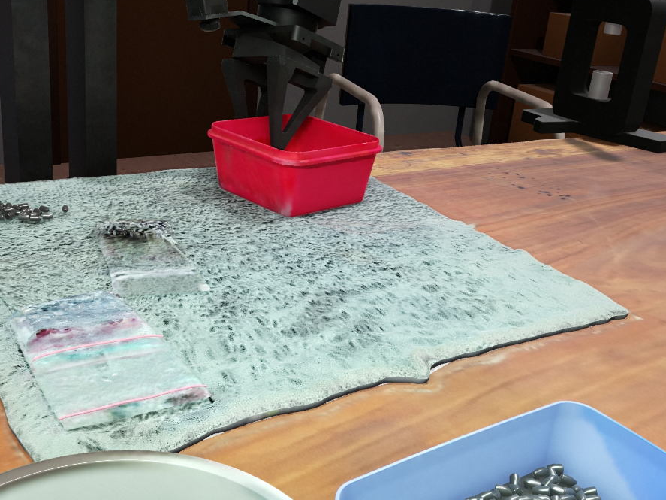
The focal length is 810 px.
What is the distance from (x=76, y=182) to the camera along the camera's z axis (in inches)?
27.38

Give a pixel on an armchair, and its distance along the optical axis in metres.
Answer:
(381, 50), 2.071 metres

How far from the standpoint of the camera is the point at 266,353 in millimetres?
451

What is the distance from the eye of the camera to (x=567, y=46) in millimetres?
1107

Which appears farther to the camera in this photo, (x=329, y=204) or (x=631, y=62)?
(x=631, y=62)

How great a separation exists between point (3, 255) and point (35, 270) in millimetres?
34

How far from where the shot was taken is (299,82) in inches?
28.30

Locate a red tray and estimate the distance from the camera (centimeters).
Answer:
(325, 147), 74.7 centimeters

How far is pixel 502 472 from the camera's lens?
339mm

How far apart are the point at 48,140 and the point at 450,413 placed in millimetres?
865

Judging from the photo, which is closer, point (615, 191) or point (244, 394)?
point (244, 394)

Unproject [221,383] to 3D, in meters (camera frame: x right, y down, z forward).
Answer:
(-0.057, 0.069, 0.413)

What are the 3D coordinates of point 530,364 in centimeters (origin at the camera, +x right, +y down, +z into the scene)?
(11.8, 6.8, 48.0)

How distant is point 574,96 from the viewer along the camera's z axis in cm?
111.0

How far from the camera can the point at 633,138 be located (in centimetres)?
106.4

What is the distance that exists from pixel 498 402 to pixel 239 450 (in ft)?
0.48

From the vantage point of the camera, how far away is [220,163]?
0.69 metres

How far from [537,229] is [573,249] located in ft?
0.15

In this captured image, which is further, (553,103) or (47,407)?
(553,103)
